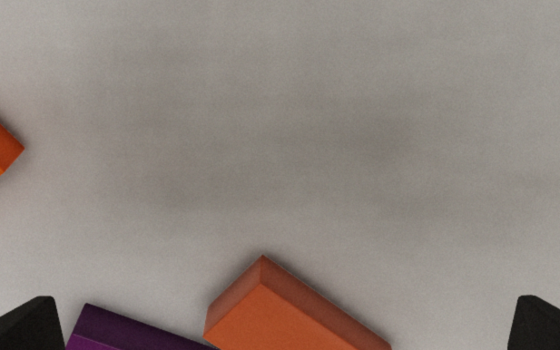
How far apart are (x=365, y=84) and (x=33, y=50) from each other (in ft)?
0.291

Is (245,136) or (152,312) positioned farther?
(152,312)

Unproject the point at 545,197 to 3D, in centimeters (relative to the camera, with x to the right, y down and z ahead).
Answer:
(8.0, 0.7, 18.1)

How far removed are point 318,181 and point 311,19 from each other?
0.157 feet

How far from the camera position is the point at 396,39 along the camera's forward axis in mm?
159

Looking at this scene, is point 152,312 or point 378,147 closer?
point 378,147

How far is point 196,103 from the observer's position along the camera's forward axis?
0.169 meters

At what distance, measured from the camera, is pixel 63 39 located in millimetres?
161

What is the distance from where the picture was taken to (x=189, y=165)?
0.178 m

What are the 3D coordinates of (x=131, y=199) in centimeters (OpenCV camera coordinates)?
(-4.4, 0.7, 18.4)

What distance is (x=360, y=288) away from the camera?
198 millimetres

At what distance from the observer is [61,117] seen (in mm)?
171

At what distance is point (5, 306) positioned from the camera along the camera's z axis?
20.4cm

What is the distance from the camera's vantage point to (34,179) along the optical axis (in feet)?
0.594

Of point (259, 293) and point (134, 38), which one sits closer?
point (134, 38)

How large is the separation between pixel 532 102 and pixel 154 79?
10.4 cm

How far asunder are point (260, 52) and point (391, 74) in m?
0.036

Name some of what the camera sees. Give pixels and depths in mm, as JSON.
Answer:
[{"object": "orange block", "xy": [281, 341], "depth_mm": 189}]
